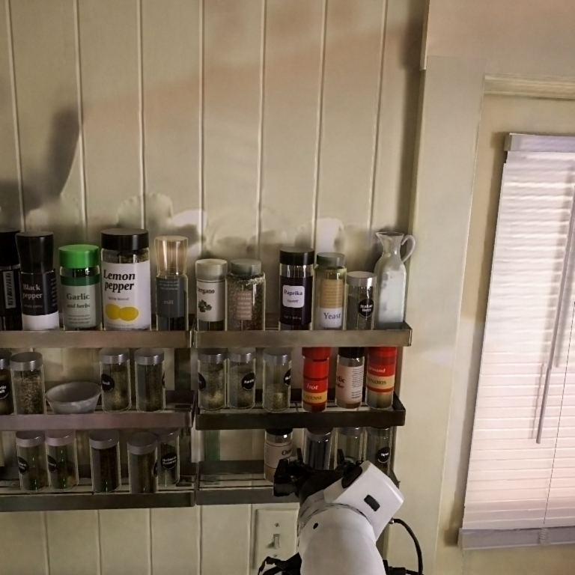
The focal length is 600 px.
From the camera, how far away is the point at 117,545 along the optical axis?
0.99 m

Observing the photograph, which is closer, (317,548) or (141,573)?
(317,548)

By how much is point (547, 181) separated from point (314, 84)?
44.4cm

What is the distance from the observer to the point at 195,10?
2.648 feet

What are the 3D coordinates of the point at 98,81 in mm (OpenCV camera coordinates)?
(-258, -281, 817)

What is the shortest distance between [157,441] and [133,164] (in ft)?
1.35

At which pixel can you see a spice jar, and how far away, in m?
[244,283], 0.823 m

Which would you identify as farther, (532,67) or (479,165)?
(479,165)

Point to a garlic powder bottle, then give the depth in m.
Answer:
(353, 390), 0.909 m

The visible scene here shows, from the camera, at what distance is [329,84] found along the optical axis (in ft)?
2.77

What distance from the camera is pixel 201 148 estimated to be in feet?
2.80

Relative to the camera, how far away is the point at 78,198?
2.794 ft

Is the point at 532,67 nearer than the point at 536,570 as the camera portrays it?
Yes

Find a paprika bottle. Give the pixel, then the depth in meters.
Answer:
(296, 276), 0.836 meters

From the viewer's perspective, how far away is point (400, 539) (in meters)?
1.01

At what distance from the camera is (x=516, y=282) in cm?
104.4

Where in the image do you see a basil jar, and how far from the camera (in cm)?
(117,398), 87.8 cm

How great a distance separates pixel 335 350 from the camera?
0.94m

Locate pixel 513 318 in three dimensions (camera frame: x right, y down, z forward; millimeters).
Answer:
(402, 55, 1060)

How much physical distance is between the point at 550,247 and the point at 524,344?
0.18 metres

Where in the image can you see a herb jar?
[362,290]

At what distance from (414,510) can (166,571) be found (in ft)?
1.42

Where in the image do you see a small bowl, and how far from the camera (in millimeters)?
[75,391], 902 millimeters
